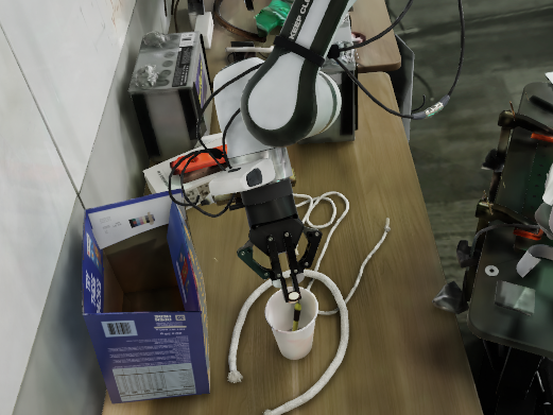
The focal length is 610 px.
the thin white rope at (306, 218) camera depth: 127.2 centimetres.
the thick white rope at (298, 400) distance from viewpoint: 99.2 centimetres.
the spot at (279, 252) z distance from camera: 91.4 centimetres.
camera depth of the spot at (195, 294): 89.5 centimetres.
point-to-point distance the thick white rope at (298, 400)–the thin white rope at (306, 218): 40.4 centimetres.
